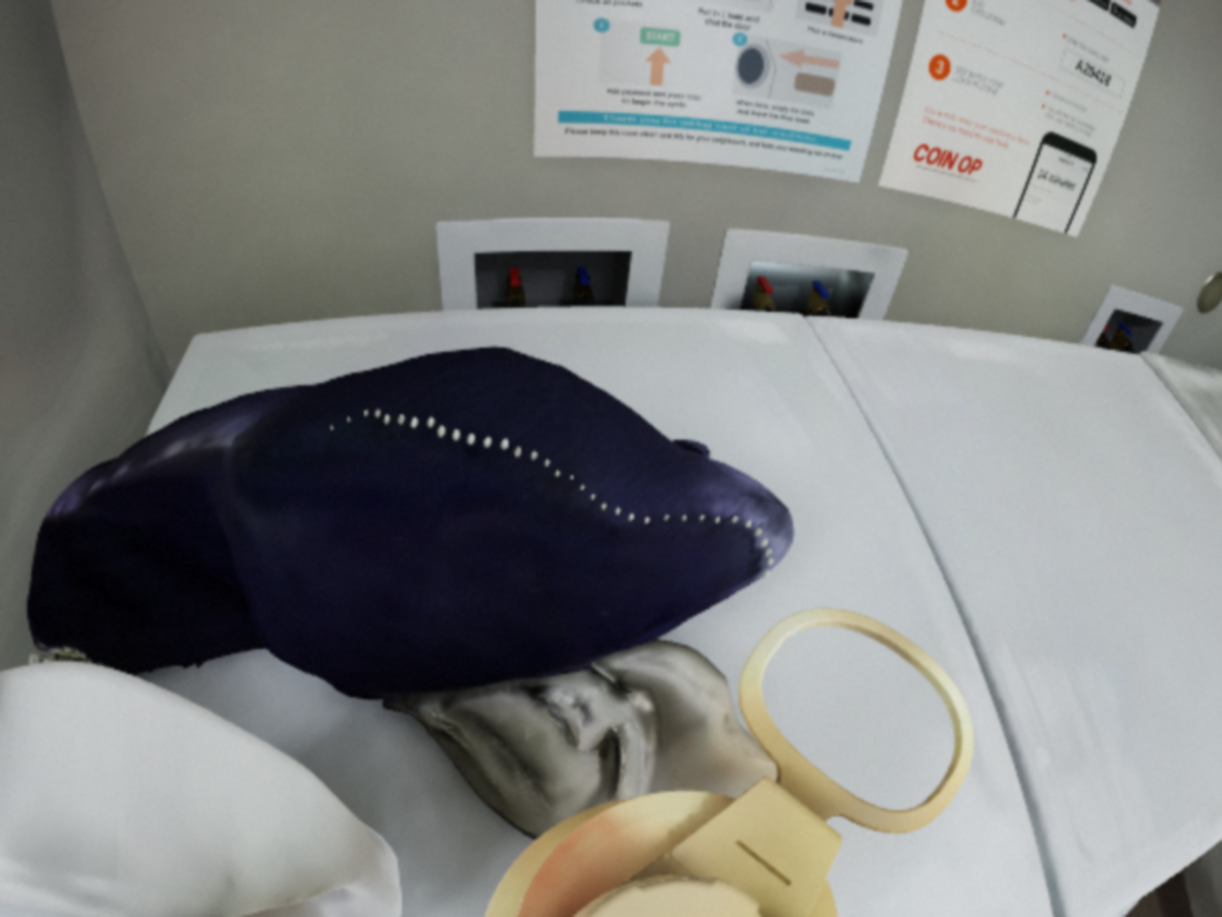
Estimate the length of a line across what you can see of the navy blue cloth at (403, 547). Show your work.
Real size: about 18.3 cm
Opposite edges: (375, 368), (426, 692)
Size in pixels = sqrt((426 - 375)^2 + (692 - 368)^2) = 328 px
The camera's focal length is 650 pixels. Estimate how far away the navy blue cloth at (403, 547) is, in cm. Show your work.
Distance from the camera = focal length * real size / size in pixels = 650 * 18.3 / 328 = 36.3 cm
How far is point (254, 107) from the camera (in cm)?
55.6
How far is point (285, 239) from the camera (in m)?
0.691
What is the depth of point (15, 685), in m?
0.136
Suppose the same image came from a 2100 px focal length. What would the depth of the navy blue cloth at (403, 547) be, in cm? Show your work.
Distance from the camera = focal length * real size / size in pixels = 2100 * 18.3 / 328 = 117.2 cm
